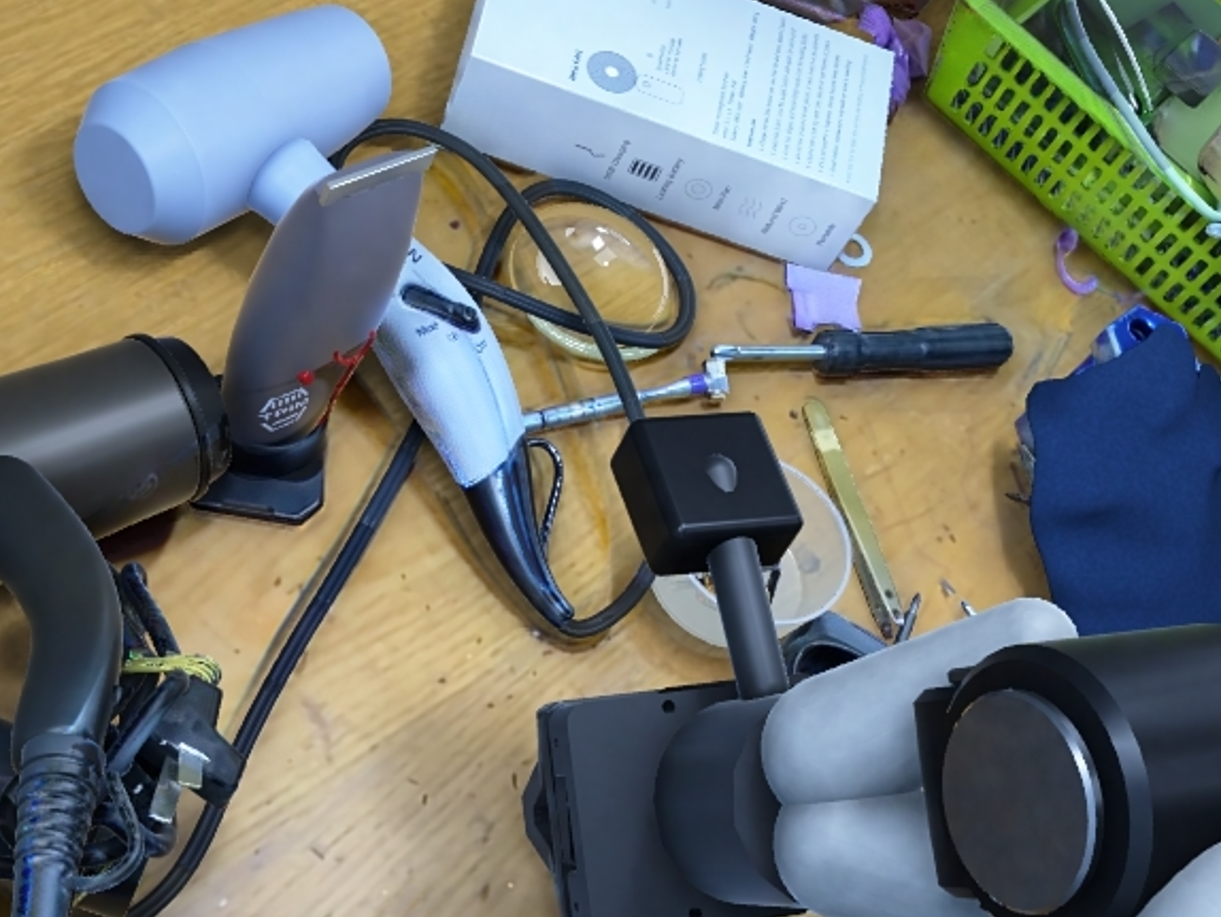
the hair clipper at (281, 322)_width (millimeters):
44
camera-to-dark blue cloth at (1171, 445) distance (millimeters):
759
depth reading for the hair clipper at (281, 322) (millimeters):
631
